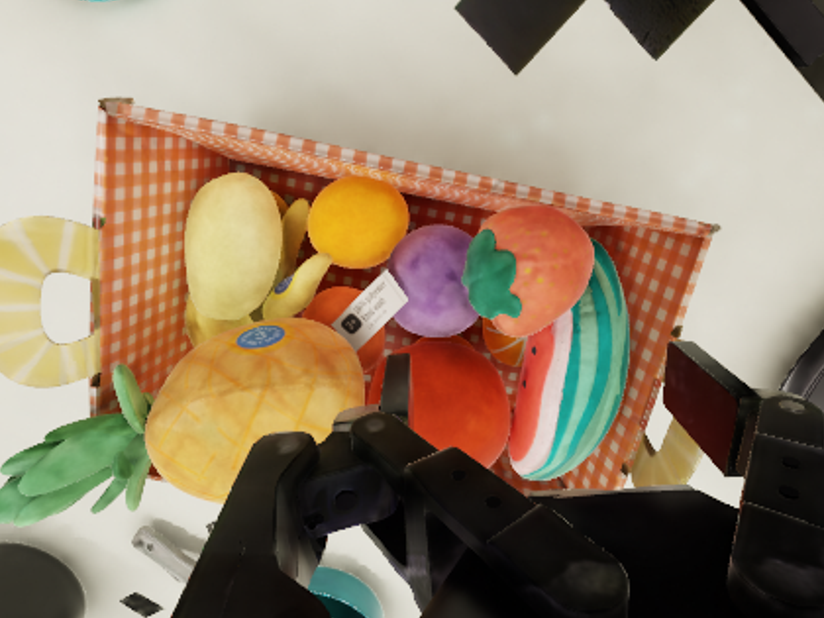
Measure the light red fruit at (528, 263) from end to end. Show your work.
Real span ≈ 5.5 cm
Edge pixels: (479, 313), (573, 219)
Span in pixels = √((573 - 479)² + (313 - 219)²) = 133 px
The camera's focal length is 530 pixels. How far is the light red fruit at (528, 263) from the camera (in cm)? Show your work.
Depth = focal length · real span / span in pixels = 530 · 5.5 / 133 = 21.9 cm
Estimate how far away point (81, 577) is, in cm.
41.6
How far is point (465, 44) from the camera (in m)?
0.296
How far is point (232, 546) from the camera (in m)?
0.085
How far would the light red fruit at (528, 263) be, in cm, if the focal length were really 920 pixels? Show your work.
Depth = focal length · real span / span in pixels = 920 · 5.5 / 133 = 38.0 cm
